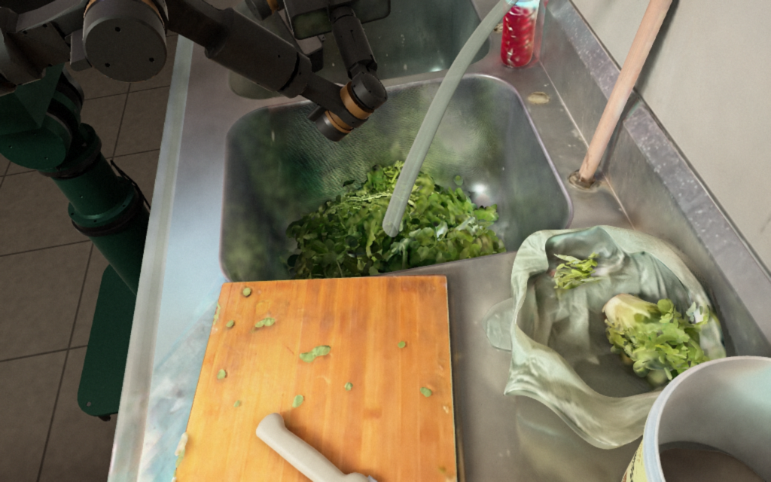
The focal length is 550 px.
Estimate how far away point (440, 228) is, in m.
1.074
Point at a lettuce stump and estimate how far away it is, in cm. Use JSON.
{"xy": [650, 340], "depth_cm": 57.8}
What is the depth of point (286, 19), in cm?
108.6
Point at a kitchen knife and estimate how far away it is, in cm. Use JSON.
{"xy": [296, 454], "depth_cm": 56.1}
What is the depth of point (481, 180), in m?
1.180
